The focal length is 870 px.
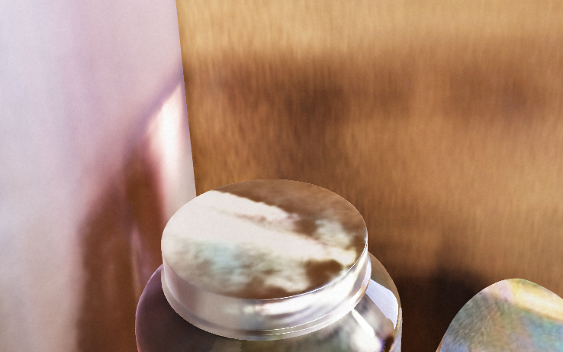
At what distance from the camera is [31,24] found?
234 mm

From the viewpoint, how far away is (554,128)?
0.337 meters

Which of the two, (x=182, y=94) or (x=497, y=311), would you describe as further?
(x=182, y=94)

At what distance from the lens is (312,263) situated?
0.810 ft

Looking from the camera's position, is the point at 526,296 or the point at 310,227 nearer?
the point at 310,227

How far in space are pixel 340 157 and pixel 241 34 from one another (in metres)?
0.066

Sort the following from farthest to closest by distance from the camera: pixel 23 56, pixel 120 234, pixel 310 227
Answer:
pixel 120 234 > pixel 310 227 > pixel 23 56

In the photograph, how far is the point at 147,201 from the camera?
1.087ft

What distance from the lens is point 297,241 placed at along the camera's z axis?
25.6 centimetres

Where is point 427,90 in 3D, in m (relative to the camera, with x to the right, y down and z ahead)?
(0.057, -0.034, 0.340)

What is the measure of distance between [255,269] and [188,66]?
0.137 metres

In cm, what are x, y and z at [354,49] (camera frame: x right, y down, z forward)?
(2.8, -4.9, 33.8)

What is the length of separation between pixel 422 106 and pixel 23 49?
0.552 ft

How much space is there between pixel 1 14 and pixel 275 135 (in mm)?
164

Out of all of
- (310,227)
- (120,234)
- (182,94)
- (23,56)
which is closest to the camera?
(23,56)

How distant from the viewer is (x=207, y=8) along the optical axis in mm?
343

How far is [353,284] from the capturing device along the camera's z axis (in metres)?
0.249

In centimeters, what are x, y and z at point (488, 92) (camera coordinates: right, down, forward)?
(8.0, -3.3, 33.5)

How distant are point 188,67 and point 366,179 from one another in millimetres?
88

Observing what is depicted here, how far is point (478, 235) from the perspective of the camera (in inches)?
14.58

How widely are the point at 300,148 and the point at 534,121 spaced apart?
0.096 m

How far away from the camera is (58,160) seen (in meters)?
0.256

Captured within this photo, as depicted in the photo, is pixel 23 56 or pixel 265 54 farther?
pixel 265 54
